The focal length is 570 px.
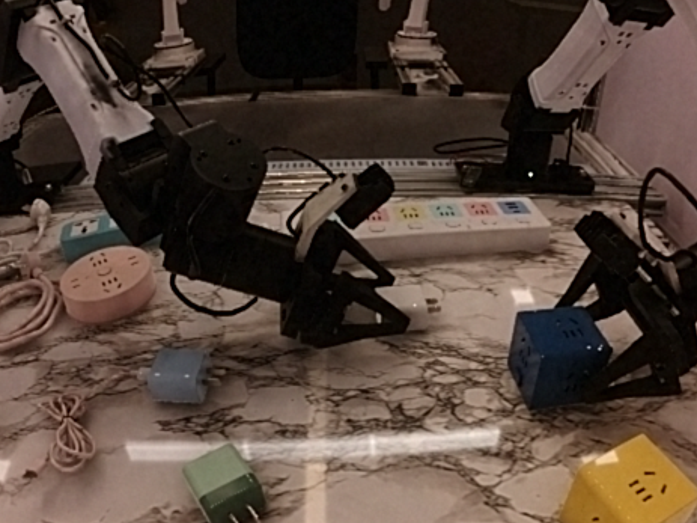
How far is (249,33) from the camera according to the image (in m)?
2.043

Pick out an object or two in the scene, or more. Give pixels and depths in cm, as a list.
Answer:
- yellow plug adapter [604, 502]: 27.5 cm
- green plug adapter [229, 496]: 32.7 cm
- pink round power strip [98, 297]: 51.2 cm
- blue cube plug [571, 353]: 38.2 cm
- light blue plug adapter [179, 380]: 42.0 cm

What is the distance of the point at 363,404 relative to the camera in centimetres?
42.9

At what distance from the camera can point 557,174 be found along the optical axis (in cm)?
77.6

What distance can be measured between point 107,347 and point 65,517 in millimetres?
185

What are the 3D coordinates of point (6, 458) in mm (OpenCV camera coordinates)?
(-281, 148, 381)

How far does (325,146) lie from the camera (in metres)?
0.912

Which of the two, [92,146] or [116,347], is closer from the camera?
[92,146]

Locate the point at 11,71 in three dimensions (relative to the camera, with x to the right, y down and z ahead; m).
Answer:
(-0.352, -0.197, 0.495)

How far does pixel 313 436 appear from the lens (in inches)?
15.86

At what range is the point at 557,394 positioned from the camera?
40.1 centimetres

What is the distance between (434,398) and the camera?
0.431 metres

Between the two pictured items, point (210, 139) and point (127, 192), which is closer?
point (210, 139)

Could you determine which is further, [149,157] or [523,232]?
[523,232]

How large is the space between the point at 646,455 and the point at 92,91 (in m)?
0.506

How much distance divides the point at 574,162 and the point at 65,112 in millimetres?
744

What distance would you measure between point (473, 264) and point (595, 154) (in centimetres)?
48.8

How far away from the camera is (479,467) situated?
1.215 feet
